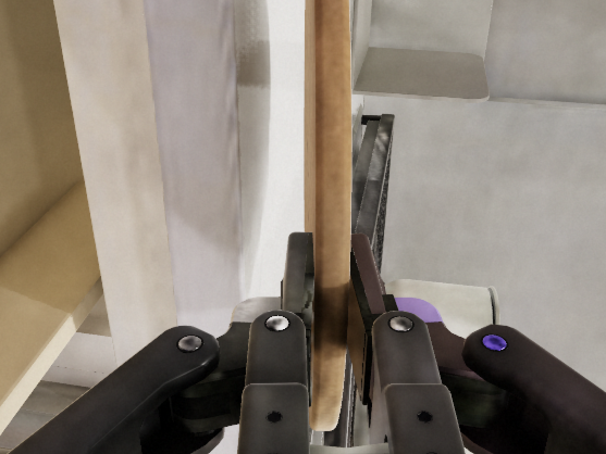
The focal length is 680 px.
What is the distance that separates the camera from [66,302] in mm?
400

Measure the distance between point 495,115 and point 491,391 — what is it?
32.74 inches

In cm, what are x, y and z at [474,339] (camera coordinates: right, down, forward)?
(3.6, 2.3, 14.1)

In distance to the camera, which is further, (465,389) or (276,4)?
(276,4)

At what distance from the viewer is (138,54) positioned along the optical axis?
32.0 cm

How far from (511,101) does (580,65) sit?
0.312 feet

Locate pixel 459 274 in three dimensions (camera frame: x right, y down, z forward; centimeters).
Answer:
(24.5, 7.4, 105.8)

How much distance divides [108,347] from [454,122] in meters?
0.648

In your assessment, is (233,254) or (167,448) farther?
(233,254)

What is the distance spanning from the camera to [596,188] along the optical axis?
947mm

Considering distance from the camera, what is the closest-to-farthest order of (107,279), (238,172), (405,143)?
(238,172)
(107,279)
(405,143)

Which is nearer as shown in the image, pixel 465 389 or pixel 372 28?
pixel 465 389

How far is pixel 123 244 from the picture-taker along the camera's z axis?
38.0cm

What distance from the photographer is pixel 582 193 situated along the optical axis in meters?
0.955

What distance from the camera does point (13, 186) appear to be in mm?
446

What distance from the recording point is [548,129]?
91.7 centimetres

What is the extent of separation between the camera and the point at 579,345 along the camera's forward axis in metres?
1.086

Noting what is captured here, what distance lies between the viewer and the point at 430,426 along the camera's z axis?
116 millimetres

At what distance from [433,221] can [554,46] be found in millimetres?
295

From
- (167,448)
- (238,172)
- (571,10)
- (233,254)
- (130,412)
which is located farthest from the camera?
(571,10)

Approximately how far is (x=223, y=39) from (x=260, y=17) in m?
0.046

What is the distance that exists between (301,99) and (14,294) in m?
0.216

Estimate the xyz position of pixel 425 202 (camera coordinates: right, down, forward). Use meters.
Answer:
(0.182, -0.036, 1.006)
